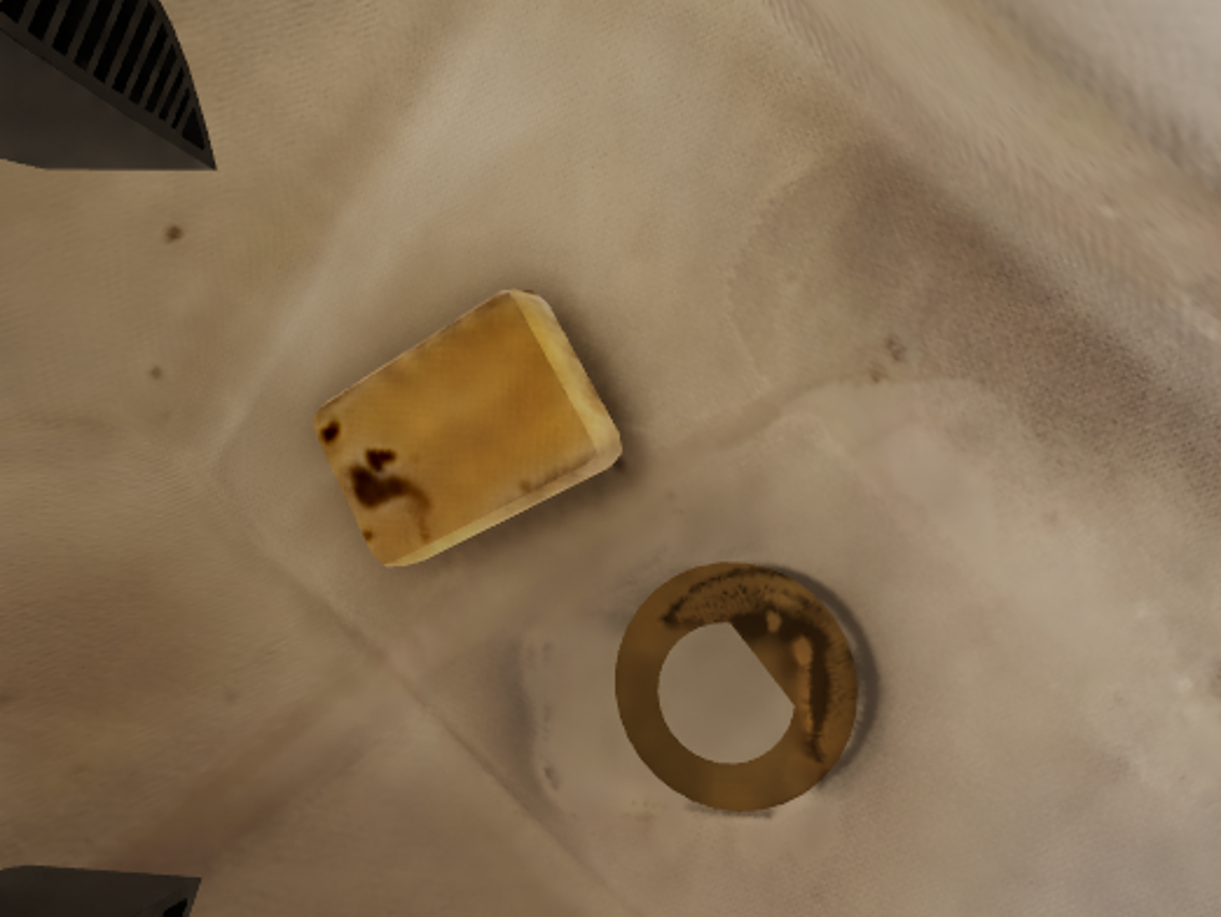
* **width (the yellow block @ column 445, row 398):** 5.5 cm
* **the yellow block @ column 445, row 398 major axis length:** 7.8 cm
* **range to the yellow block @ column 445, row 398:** 35.6 cm
